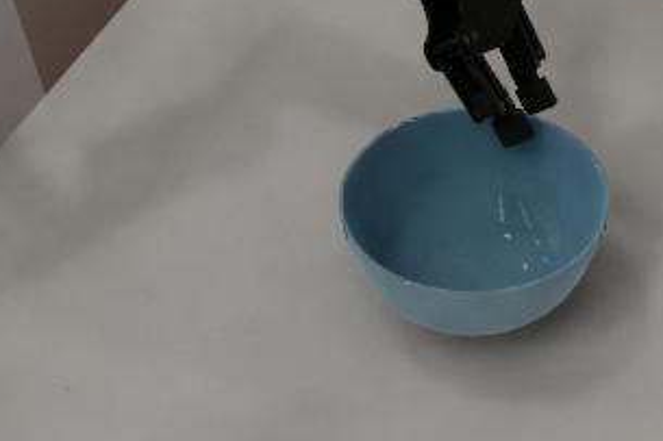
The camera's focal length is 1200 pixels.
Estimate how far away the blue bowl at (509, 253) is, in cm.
67.0
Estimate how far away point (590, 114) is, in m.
0.815
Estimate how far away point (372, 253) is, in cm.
71.1
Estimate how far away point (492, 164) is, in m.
0.733
